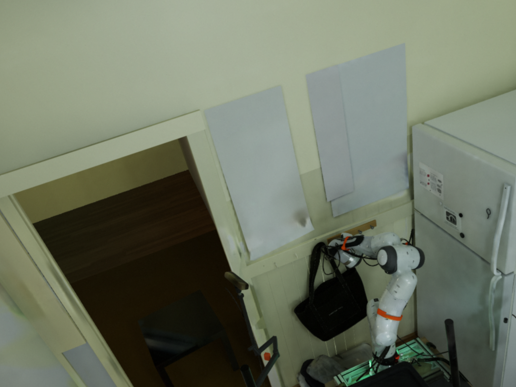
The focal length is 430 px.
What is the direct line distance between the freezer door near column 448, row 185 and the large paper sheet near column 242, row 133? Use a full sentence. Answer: The segment joining the freezer door near column 448, row 185 and the large paper sheet near column 242, row 133 has a length of 106 centimetres.
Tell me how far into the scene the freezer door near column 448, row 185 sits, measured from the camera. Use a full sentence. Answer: The distance between the camera and the freezer door near column 448, row 185 comes out to 218 centimetres.
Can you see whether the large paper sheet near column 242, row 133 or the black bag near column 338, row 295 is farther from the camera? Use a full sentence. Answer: Between the large paper sheet near column 242, row 133 and the black bag near column 338, row 295, the one lying at greater depth is the black bag.
